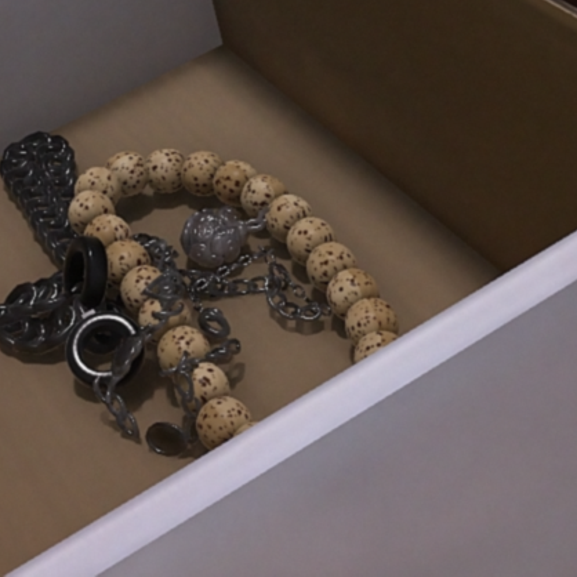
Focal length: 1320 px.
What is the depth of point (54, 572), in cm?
13.8
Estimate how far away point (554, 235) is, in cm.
22.8
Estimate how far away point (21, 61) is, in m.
0.309
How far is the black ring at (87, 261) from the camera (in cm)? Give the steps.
Actual size ≈ 1.4 cm
Edges: (82, 305), (89, 236)
Apparent size = √((89 - 82)² + (305 - 236)²) = 69 px
Depth = focal length × actual size / apparent size = 1320 × 1.4 / 69 = 26.8 cm
